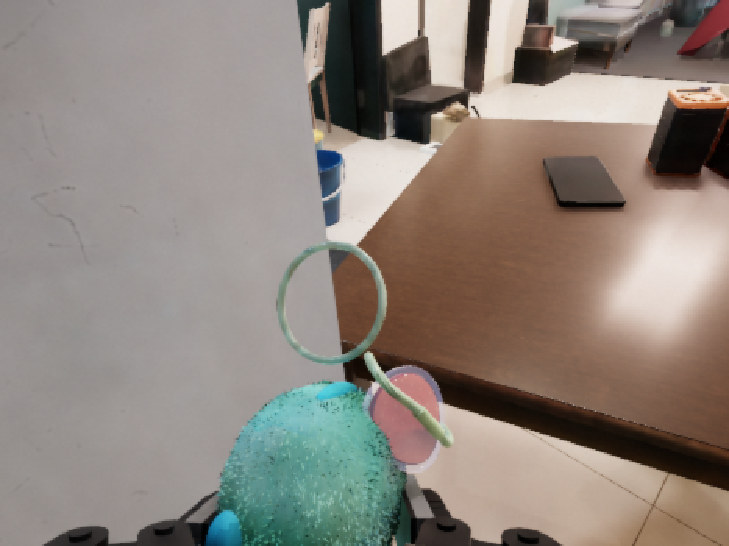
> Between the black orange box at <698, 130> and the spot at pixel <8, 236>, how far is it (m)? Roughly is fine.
0.78 metres
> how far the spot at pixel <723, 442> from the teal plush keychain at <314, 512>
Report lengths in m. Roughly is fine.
0.35 metres
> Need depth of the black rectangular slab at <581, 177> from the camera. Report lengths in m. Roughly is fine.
0.68 metres
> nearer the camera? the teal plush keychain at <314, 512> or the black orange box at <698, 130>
The teal plush keychain
